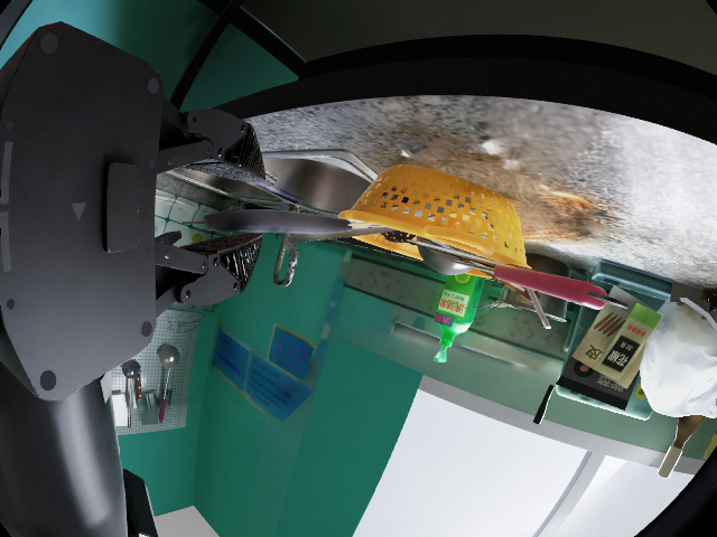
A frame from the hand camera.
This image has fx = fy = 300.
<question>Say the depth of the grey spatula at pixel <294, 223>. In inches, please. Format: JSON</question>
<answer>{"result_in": 8.7}</answer>
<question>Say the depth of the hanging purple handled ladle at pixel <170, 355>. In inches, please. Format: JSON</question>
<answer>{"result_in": 39.2}</answer>
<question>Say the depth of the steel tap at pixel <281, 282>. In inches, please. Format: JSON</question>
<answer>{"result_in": 30.1}</answer>
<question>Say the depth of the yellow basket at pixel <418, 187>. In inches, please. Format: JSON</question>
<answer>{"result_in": 11.2}</answer>
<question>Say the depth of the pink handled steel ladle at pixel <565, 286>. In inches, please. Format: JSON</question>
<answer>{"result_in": 5.4}</answer>
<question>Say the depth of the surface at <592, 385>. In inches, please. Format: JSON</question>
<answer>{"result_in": 16.1}</answer>
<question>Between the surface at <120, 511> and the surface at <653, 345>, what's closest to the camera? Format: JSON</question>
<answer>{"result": "surface at <120, 511>"}</answer>
